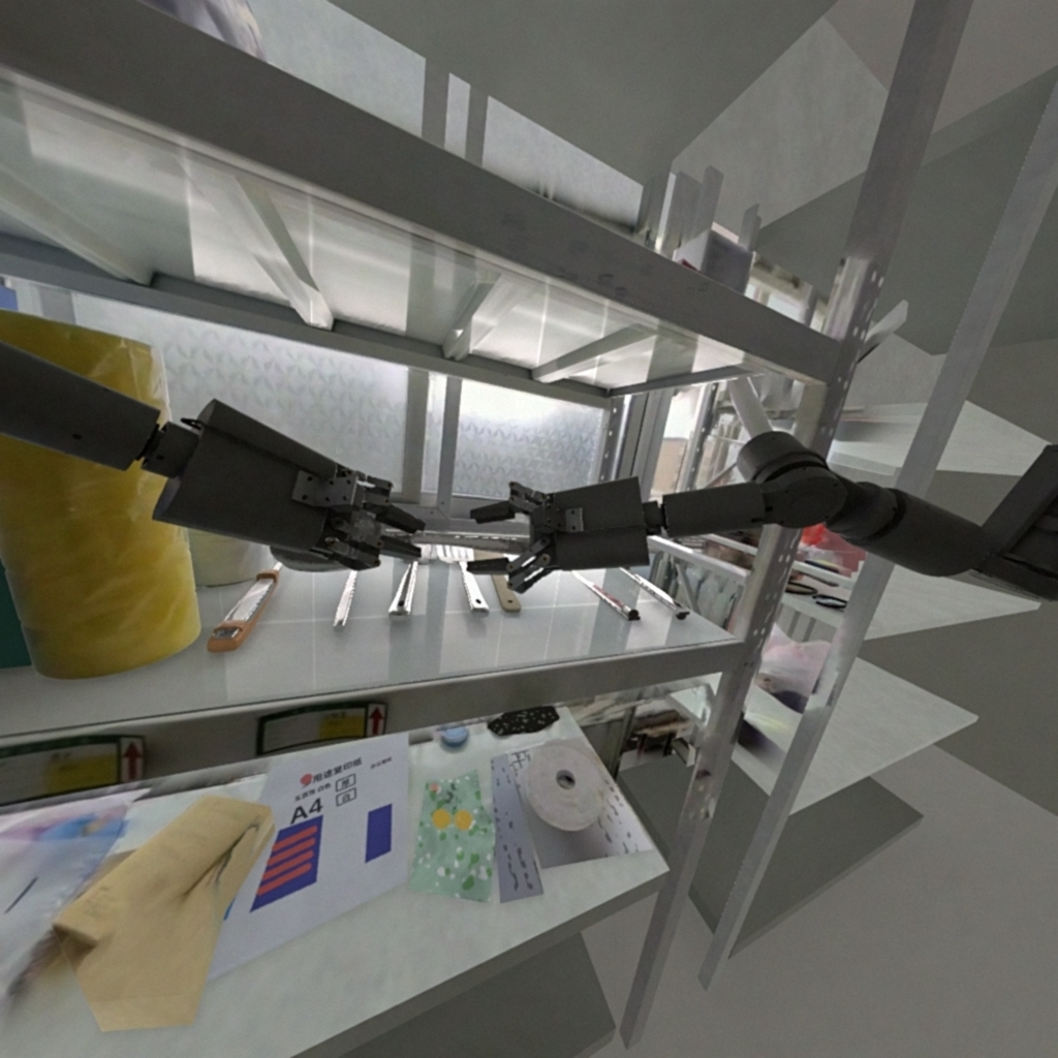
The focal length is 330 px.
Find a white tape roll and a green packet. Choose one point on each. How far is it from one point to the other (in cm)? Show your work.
White tape roll: pixel (578, 774), depth ~ 72.9 cm
Green packet: pixel (455, 845), depth ~ 58.2 cm
Gap across the image ~ 24.2 cm
Depth gap = 72.9 - 58.2 = 14.7 cm
Straight-line distance = sqrt(gap across the image**2 + depth gap**2) = sqrt(24.2**2 + 14.7**2) = 28.3 cm
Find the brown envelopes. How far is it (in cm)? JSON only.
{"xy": [149, 933], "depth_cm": 40.2}
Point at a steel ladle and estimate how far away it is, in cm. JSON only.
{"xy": [248, 605], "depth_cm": 36.3}
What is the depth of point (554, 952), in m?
0.808
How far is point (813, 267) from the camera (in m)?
0.925
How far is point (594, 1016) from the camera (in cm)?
72.4
